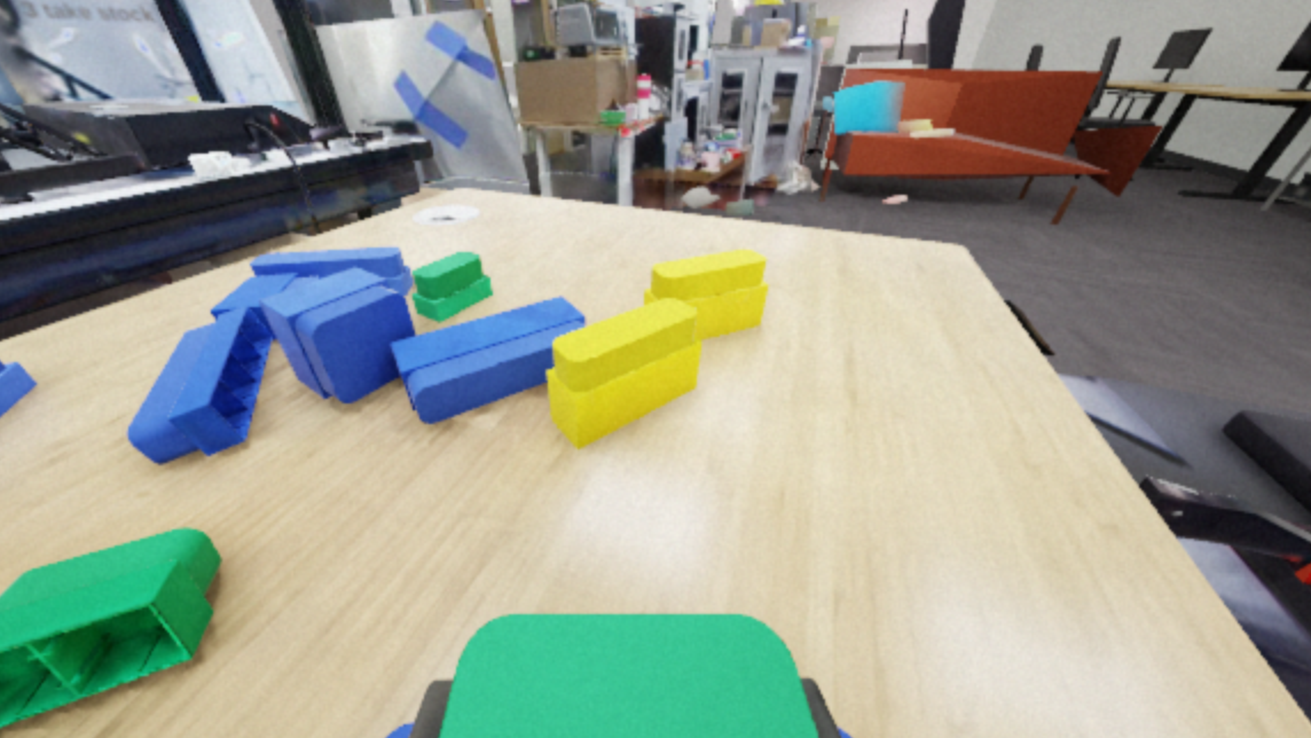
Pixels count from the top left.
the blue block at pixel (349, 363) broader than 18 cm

no

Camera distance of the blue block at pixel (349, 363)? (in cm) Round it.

26 cm

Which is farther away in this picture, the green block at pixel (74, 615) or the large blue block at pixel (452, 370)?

the large blue block

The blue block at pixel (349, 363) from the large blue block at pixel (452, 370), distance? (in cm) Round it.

7 cm

